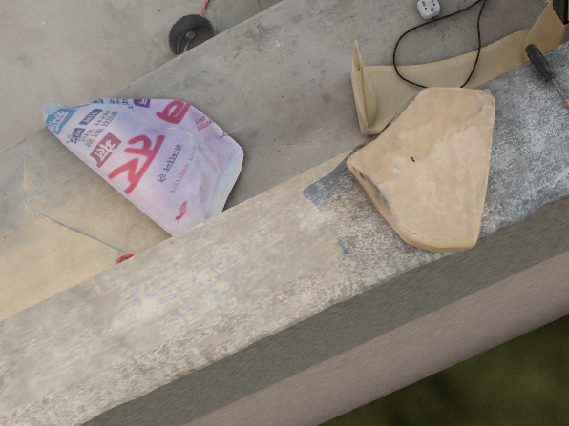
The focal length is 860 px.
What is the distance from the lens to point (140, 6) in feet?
8.709

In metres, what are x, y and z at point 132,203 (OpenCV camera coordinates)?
(-0.375, -0.024, 2.099)

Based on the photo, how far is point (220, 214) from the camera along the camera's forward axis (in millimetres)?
1668

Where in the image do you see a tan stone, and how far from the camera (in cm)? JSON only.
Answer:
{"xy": [438, 129], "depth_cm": 158.7}

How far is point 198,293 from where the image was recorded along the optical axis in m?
1.638

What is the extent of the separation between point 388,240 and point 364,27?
0.711 meters

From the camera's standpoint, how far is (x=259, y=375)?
2.109 metres

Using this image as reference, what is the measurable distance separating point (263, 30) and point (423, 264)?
0.823 meters

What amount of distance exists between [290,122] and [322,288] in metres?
0.603

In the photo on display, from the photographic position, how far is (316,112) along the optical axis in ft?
6.848

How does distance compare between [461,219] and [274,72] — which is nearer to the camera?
[461,219]

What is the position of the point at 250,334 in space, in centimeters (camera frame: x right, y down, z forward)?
(-6.4, 22.9, 160.9)

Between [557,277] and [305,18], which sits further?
[557,277]

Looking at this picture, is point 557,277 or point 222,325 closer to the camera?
point 222,325

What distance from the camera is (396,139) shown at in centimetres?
159.5

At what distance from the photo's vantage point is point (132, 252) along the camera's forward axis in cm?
207.0

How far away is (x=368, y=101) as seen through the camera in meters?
1.945

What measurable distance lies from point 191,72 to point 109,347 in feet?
2.647
